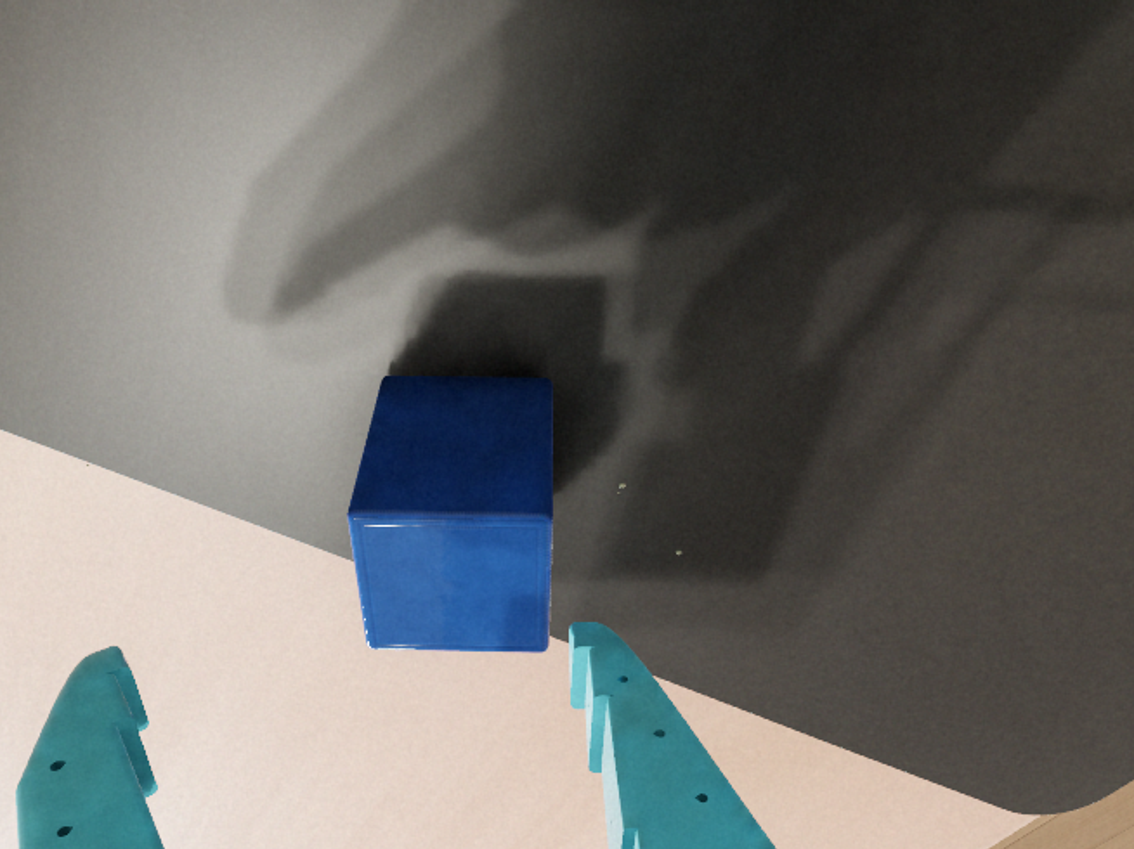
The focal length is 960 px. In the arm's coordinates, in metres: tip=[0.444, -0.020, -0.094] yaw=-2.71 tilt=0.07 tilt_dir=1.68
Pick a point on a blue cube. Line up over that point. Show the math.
Blue cube: at (429, 576)
Where the gripper would land: (460, 593)
Offset right in the image ≈ -0.005 m
Offset up in the image ≈ 0.003 m
Image right, in the arm's axes = (cos(yaw), sin(yaw)) = (cos(-2.71), sin(-2.71)) = (-0.908, -0.418)
Image up, in the arm's axes = (-sin(yaw), cos(yaw)) = (0.418, -0.908)
Move = offset right × image right + offset up × image up = -0.005 × (-0.908, -0.418) + 0.003 × (0.418, -0.908) = (0.006, -0.001) m
Target = tip + move = (0.444, -0.020) + (0.006, -0.001) = (0.450, -0.021) m
Length of the move = √(0.006² + (-0.001)²) = 0.006 m
Lined up before the move (within 0.02 m)? 0.006 < 0.02, so yes
